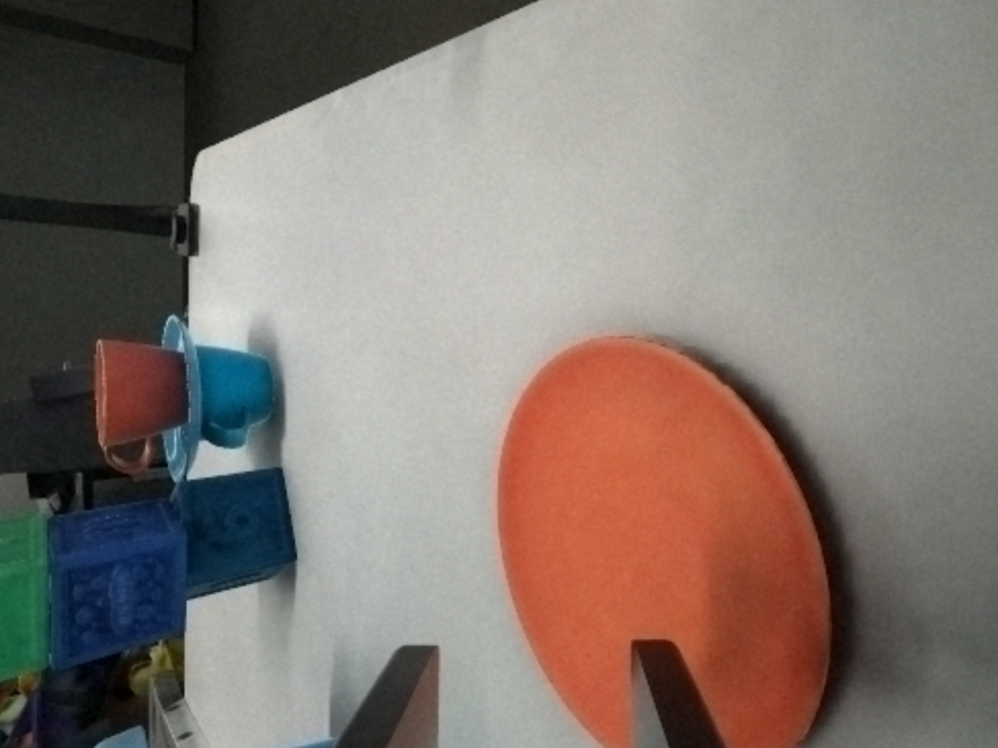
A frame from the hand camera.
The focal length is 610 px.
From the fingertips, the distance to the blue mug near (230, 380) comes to 12.8 inches.
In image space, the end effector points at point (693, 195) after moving up.
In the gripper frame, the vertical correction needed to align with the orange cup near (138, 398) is 1.7 inches up.
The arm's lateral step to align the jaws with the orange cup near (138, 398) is 8.5 inches to the left.
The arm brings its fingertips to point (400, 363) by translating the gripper 2.3 inches to the left, 2.3 inches up and 6.0 inches forward.
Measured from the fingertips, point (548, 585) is 3.3 inches away.
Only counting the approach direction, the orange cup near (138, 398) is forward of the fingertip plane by 9.1 inches.
